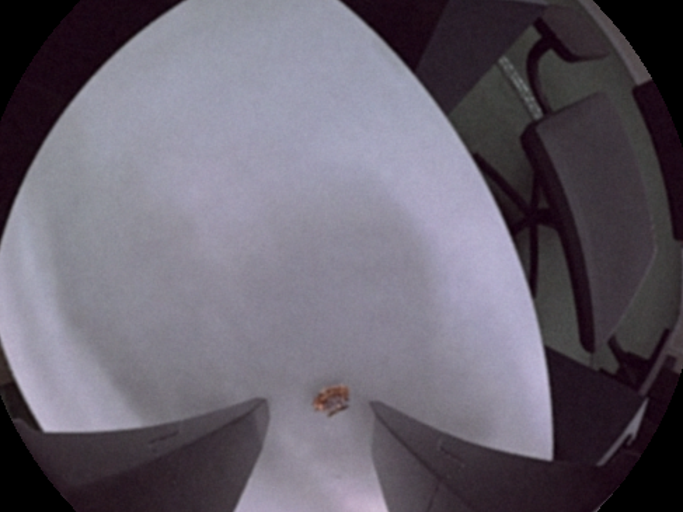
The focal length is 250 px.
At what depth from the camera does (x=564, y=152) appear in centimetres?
27.0

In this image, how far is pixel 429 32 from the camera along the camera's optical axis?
0.386 ft

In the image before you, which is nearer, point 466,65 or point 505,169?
point 466,65

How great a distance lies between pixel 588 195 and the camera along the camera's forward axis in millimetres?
275

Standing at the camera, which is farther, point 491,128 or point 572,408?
point 491,128

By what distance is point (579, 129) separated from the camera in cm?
26.8

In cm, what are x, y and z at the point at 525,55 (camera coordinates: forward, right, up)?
(67.5, 86.9, 94.2)

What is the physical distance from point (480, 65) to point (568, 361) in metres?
0.487

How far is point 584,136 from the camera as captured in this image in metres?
0.269

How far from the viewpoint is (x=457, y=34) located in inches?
4.81

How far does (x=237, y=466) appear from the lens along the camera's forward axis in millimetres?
45

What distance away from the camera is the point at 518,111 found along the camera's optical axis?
2.275ft

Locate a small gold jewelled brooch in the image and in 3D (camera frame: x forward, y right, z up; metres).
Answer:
[323, 404], at (0.076, -0.006, -0.052)

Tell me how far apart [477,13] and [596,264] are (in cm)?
44.8

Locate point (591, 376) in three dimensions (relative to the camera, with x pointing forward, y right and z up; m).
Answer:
(0.227, 0.410, -0.195)

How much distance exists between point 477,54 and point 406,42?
0.085 metres

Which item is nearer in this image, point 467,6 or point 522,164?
point 467,6

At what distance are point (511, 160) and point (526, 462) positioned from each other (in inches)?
38.07
